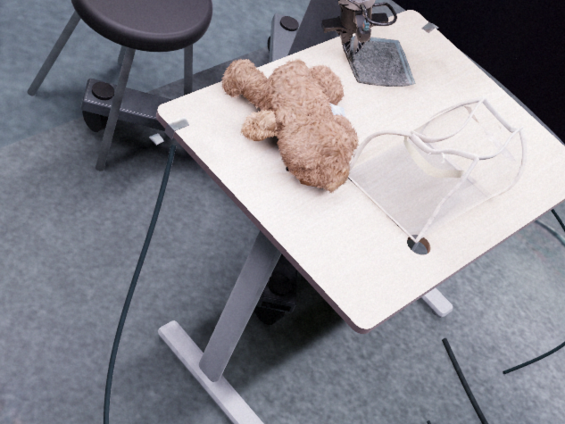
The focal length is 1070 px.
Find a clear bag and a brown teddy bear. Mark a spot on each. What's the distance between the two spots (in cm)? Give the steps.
Clear bag: pixel (421, 164), depth ~ 202.1 cm
Brown teddy bear: pixel (282, 95), depth ~ 204.3 cm
Gap in the image plane ~ 29.4 cm
Depth gap = 204.3 - 202.1 = 2.2 cm
Distance = sqrt(gap in the image plane**2 + depth gap**2) = sqrt(29.4**2 + 2.2**2) = 29.5 cm
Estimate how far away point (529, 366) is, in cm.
277.2
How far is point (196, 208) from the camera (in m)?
2.739
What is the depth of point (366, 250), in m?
1.992
